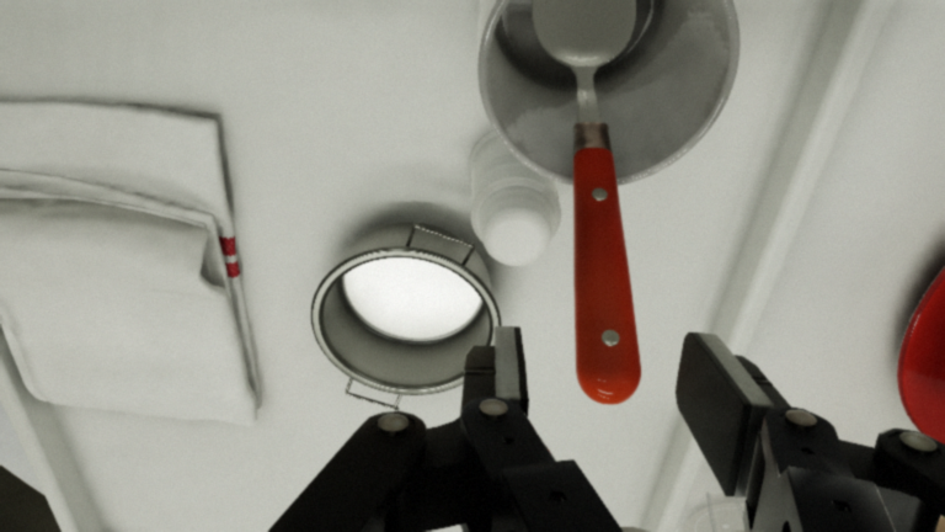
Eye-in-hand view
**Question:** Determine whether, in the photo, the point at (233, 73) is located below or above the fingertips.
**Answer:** above

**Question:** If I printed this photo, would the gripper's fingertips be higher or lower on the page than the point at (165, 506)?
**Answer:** higher

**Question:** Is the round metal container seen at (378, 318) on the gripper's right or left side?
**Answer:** left

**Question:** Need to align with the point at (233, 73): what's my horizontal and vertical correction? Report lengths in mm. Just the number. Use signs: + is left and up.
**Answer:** 146, 62

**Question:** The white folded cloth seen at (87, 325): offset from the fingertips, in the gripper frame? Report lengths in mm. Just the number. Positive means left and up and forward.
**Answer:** 256, -79, 189

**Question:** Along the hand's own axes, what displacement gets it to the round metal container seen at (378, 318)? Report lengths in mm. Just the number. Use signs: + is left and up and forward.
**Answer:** 89, -78, 200

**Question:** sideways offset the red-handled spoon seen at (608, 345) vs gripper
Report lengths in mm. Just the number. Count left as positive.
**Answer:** -5

